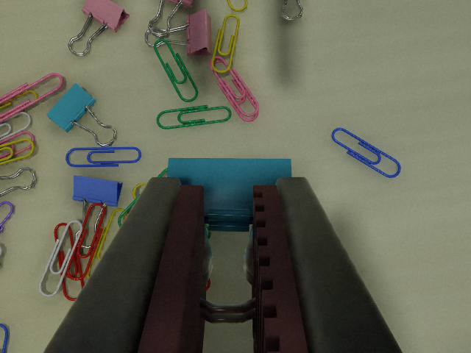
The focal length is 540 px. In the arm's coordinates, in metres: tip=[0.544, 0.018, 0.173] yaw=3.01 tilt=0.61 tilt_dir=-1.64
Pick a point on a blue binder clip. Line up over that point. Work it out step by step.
Blue binder clip: pixel (98, 192)
Going straight down, the gripper lands at: (248, 291)
Error right in the image ≈ -0.063 m
Error up in the image ≈ 0.042 m
Image right, in the arm's axes = (cos(yaw), sin(yaw)) = (cos(3.01), sin(3.01)) = (-0.991, 0.131)
Image up, in the arm's axes = (-sin(yaw), cos(yaw)) = (-0.131, -0.991)
Move = error right · image right + error up · image up = -0.063 · (-0.991, 0.131) + 0.042 · (-0.131, -0.991) = (0.057, -0.050) m
New position = tip + move = (0.544, 0.018) + (0.057, -0.050) = (0.601, -0.032) m
Distance to move = √(0.057² + (-0.050)²) = 0.076 m
Lined up already (within 0.02 m)? 0.076 ≥ 0.02, so no
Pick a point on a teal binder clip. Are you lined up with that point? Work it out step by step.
Teal binder clip: pixel (77, 104)
Going straight down, the gripper lands at: (248, 291)
Error right in the image ≈ -0.075 m
Error up in the image ≈ 0.082 m
Image right, in the arm's axes = (cos(yaw), sin(yaw)) = (cos(3.01), sin(3.01)) = (-0.991, 0.131)
Image up, in the arm's axes = (-sin(yaw), cos(yaw)) = (-0.131, -0.991)
Move = error right · image right + error up · image up = -0.075 · (-0.991, 0.131) + 0.082 · (-0.131, -0.991) = (0.064, -0.091) m
New position = tip + move = (0.544, 0.018) + (0.064, -0.091) = (0.608, -0.073) m
Distance to move = √(0.064² + (-0.091)²) = 0.111 m
Lined up (within 0.02 m)? 0.111 ≥ 0.02, so no
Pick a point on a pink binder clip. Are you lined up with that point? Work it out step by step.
Pink binder clip: pixel (102, 15)
Going straight down, the gripper lands at: (248, 291)
Error right in the image ≈ -0.067 m
Error up in the image ≈ 0.126 m
Image right, in the arm's axes = (cos(yaw), sin(yaw)) = (cos(3.01), sin(3.01)) = (-0.991, 0.131)
Image up, in the arm's axes = (-sin(yaw), cos(yaw)) = (-0.131, -0.991)
Move = error right · image right + error up · image up = -0.067 · (-0.991, 0.131) + 0.126 · (-0.131, -0.991) = (0.050, -0.134) m
New position = tip + move = (0.544, 0.018) + (0.050, -0.134) = (0.594, -0.116) m
Distance to move = √(0.050² + (-0.134)²) = 0.143 m
Lined up (within 0.02 m)? 0.143 ≥ 0.02, so no
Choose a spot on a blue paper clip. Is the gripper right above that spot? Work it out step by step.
Blue paper clip: pixel (93, 164)
Going straight down, the gripper lands at: (248, 291)
Error right in the image ≈ -0.068 m
Error up in the image ≈ 0.055 m
Image right, in the arm's axes = (cos(yaw), sin(yaw)) = (cos(3.01), sin(3.01)) = (-0.991, 0.131)
Image up, in the arm's axes = (-sin(yaw), cos(yaw)) = (-0.131, -0.991)
Move = error right · image right + error up · image up = -0.068 · (-0.991, 0.131) + 0.055 · (-0.131, -0.991) = (0.060, -0.063) m
New position = tip + move = (0.544, 0.018) + (0.060, -0.063) = (0.604, -0.045) m
Distance to move = √(0.060² + (-0.063)²) = 0.087 m
Lined up (within 0.02 m)? 0.087 ≥ 0.02, so no
